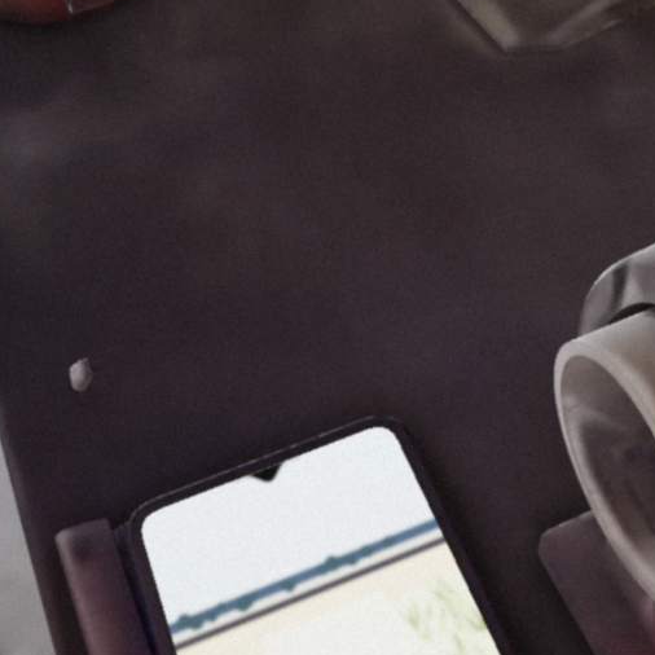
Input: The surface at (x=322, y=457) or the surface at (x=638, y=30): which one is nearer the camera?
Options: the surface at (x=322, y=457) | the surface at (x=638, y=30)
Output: the surface at (x=322, y=457)
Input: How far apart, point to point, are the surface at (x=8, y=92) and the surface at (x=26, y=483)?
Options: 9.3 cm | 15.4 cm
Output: 15.4 cm
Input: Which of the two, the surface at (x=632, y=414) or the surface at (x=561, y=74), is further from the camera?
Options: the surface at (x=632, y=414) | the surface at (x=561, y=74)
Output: the surface at (x=561, y=74)
